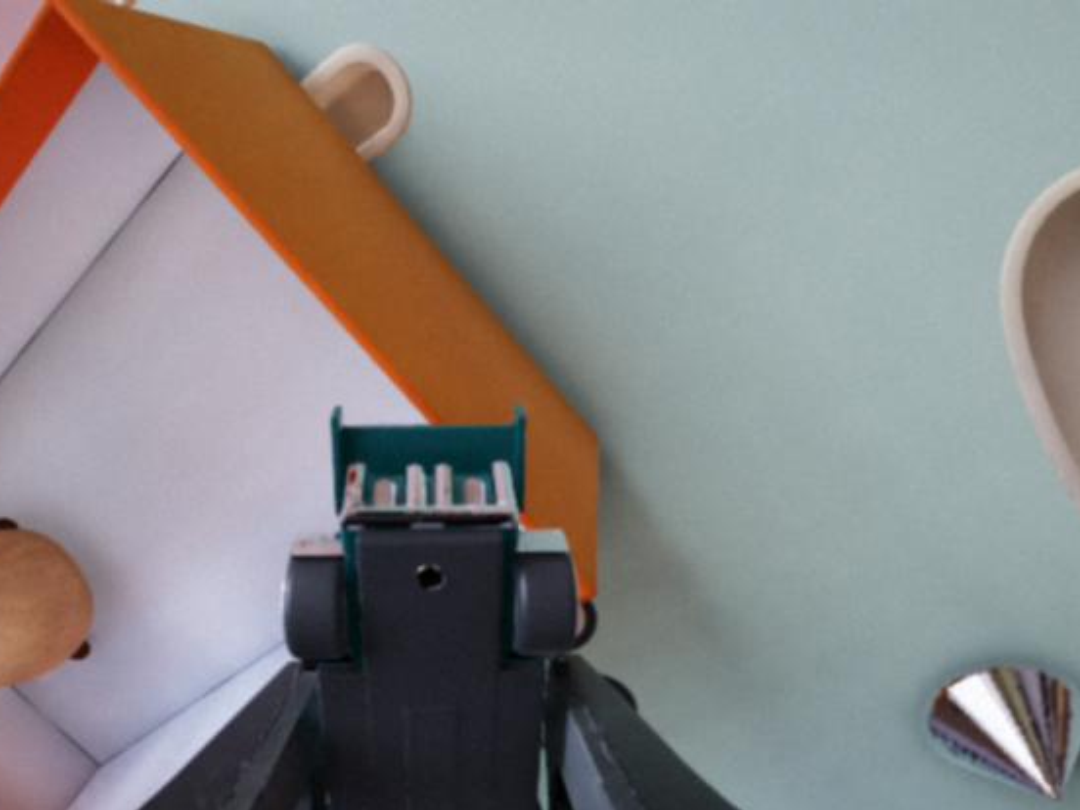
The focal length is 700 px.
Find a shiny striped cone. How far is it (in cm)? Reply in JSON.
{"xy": [1032, 722], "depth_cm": 17.2}
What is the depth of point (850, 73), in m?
0.142
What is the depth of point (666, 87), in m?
0.150
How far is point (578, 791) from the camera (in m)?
0.071
